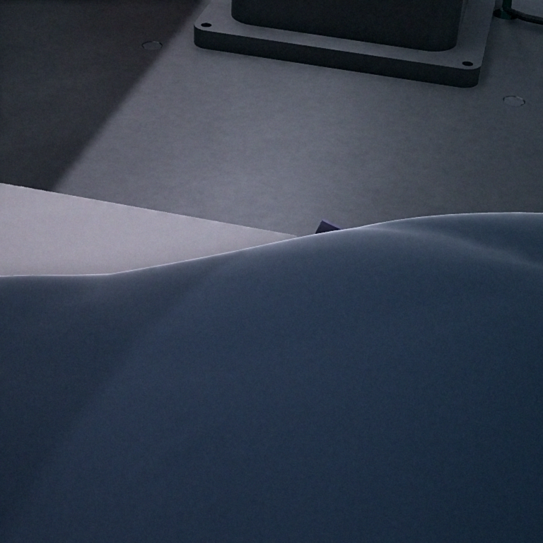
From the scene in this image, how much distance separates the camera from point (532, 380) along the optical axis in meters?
0.221

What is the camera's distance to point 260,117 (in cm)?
59.7

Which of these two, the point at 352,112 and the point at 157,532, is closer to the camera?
the point at 157,532

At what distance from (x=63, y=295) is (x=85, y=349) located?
0.028 metres

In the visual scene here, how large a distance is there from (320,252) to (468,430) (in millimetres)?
70

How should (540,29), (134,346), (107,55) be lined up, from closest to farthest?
1. (134,346)
2. (107,55)
3. (540,29)

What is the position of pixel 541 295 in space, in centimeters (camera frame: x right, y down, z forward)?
(6.1, 0.6, 24.7)

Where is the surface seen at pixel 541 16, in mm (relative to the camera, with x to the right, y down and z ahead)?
(181, -171, 733)

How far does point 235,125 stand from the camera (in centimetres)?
58.9

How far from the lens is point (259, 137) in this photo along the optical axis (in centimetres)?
57.9

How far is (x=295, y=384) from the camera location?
0.215 meters

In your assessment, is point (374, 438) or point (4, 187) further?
point (4, 187)

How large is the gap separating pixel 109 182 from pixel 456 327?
32.9cm

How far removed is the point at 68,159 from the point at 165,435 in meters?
0.373

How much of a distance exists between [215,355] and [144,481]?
4.0 centimetres

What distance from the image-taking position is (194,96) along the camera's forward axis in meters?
0.614

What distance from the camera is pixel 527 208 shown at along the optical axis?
0.535 m

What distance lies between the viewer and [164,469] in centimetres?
19.2

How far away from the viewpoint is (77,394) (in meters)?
0.210

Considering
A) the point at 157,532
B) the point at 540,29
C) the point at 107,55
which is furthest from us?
the point at 540,29

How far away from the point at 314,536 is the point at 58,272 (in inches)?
4.70

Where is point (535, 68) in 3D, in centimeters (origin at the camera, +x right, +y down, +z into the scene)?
(16.1, -12.3, 66.5)

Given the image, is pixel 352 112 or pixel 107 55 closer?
pixel 352 112
